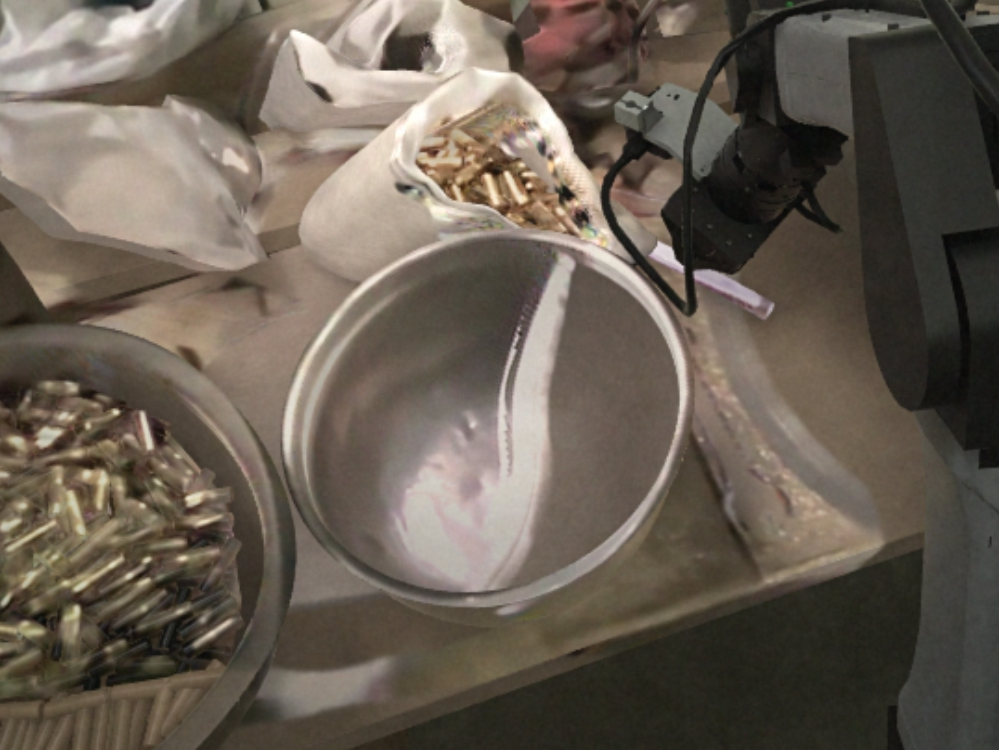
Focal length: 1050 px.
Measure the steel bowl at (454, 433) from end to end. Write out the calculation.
Actual span ~ 24.6 cm
Edges: (404, 605), (568, 234)
Span in pixels = sqrt((568 - 404)**2 + (605 - 234)**2) = 406 px
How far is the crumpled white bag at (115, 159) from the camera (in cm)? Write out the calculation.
Actual span ~ 10.3 cm
Edges: (113, 106), (119, 248)
Span in pixels = sqrt((119 - 113)**2 + (248 - 106)**2) = 142 px
Depth = focal length * actual span / span in pixels = 1050 * 10.3 / 142 = 76.2 cm
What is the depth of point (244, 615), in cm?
63.4
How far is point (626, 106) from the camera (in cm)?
71.0
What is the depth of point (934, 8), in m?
0.254
